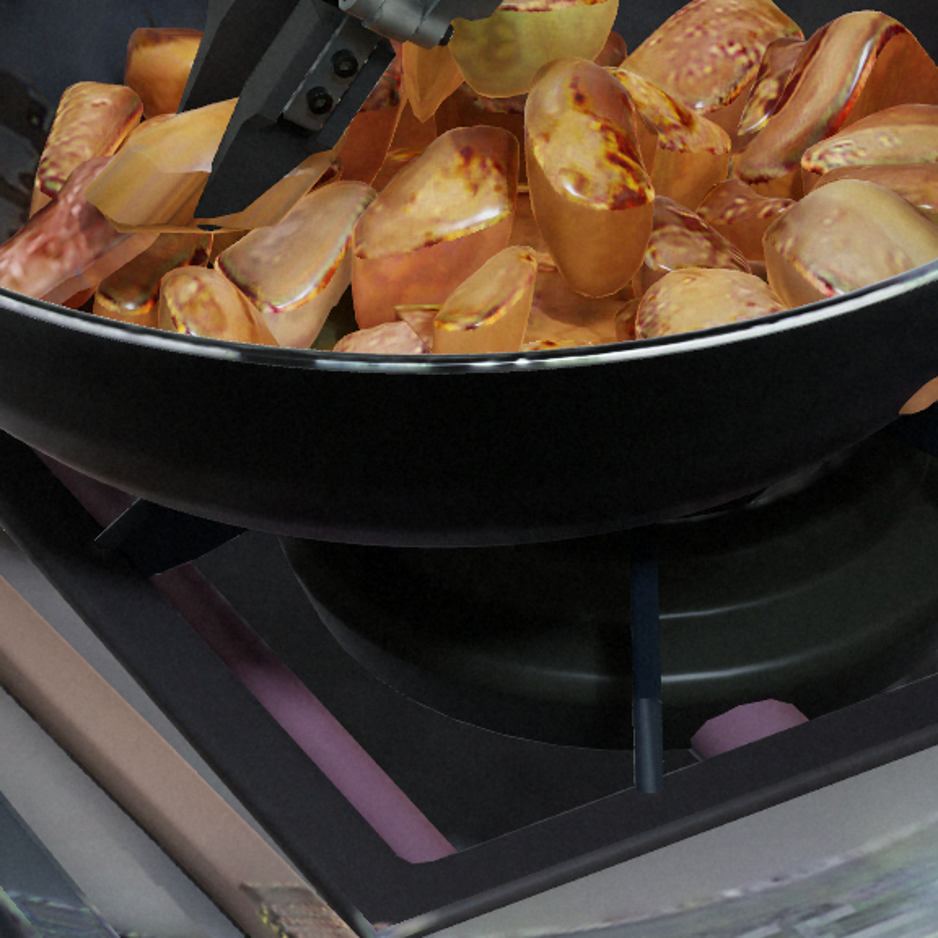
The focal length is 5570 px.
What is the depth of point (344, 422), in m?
1.13
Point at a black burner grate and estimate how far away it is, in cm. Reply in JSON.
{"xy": [51, 518], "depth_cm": 126.3}
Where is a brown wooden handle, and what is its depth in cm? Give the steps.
Pixel: (33, 671)
Edge pixels: (101, 783), (154, 731)
Size in the image = √((154 − 101)² + (783 − 731)²) = 74 px
Real size ≈ 1.6 cm
Depth = focal length × real size ÷ size in the image = 5570 × 1.6 ÷ 74 = 120.4 cm
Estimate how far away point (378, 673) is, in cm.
128.9
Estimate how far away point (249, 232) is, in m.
1.29
